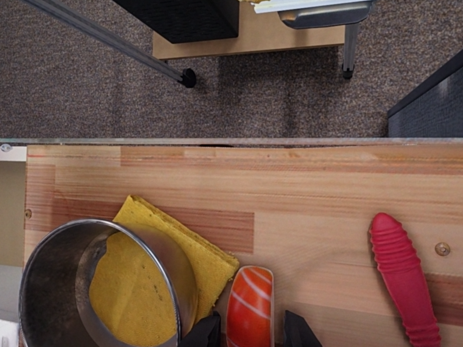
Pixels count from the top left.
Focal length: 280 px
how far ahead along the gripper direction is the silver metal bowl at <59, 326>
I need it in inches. Approximately 1.2 inches.
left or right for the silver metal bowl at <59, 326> From what I can see, left.
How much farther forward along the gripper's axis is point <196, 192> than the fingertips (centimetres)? Something like 4.0 centimetres.
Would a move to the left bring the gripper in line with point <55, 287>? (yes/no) yes
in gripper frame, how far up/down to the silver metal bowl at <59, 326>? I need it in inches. You'd move 0.5 inches down.
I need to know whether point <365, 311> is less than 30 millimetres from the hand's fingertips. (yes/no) no
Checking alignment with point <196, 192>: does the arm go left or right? Pretty sure it's left.
